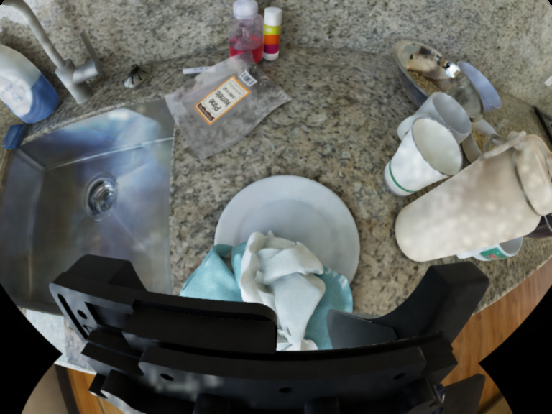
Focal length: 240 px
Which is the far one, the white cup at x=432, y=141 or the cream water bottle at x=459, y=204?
The white cup.
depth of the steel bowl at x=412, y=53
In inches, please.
16 inches.
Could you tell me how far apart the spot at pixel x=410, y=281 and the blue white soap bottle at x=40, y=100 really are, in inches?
32 inches.
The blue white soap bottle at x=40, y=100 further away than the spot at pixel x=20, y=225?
No.
